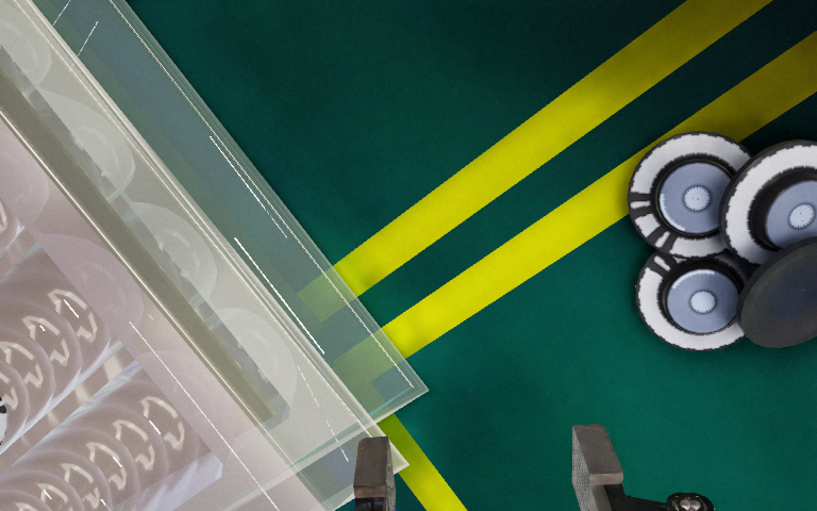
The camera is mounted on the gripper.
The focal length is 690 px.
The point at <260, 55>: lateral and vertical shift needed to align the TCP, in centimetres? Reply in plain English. Move 7.3 centimeters to the left and 8.5 centimeters up to align with the point at <260, 55>.
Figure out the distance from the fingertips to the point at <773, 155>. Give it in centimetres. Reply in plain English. The fingertips are 12.3 centimeters from the point at <773, 155>.
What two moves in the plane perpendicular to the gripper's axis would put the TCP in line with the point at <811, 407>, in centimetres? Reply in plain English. The alignment correction needed for the point at <811, 407> in the tool frame is 11.7 centimeters to the right and 2.2 centimeters down.
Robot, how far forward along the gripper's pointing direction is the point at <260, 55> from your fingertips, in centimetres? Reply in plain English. 12.0 centimeters in the pointing direction.
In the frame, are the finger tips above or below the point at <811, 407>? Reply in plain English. The finger tips appear below the point at <811, 407> in the frame.
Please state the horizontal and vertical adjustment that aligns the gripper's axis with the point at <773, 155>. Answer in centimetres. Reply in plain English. In the gripper's own frame, pointing the fingers straight at the point at <773, 155> calls for a shift of 8.7 centimeters to the right and 6.5 centimeters up.
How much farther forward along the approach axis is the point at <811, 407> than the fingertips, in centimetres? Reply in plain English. About 5.6 centimeters.
